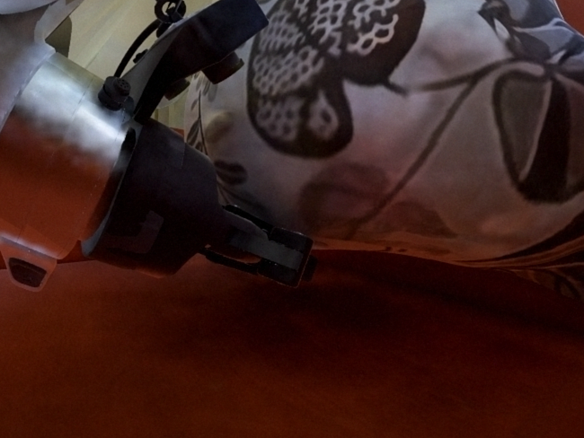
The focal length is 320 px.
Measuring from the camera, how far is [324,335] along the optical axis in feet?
0.594

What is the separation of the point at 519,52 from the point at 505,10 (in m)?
0.024

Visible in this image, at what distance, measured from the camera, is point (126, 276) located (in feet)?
0.940

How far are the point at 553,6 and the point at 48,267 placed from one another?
0.957 ft

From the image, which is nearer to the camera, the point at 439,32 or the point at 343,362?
the point at 439,32

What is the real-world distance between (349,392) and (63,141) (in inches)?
6.04

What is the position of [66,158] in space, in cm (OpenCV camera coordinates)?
(-7.9, -2.1, 9.1)

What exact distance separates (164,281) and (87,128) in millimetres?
208

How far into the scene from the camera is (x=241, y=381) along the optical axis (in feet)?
0.441

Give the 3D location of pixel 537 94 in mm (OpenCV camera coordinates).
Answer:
(94, -46, 89)

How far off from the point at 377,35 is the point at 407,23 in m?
0.014

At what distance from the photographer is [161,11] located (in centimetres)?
11.8

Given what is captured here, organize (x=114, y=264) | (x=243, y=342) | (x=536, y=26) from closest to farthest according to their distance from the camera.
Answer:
(x=536, y=26) < (x=114, y=264) < (x=243, y=342)

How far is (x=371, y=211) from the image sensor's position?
0.147 m

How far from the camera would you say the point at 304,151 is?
0.150m

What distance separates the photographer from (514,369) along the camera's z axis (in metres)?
0.124

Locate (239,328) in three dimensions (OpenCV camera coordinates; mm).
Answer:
(-33, 69, 189)

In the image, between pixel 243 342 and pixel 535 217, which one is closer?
pixel 535 217

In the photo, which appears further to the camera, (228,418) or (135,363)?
(135,363)

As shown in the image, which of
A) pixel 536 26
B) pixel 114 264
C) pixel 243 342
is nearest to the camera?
pixel 536 26

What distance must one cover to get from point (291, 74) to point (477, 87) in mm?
87

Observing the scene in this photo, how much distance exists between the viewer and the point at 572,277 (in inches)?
4.84

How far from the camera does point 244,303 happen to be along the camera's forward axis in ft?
0.757
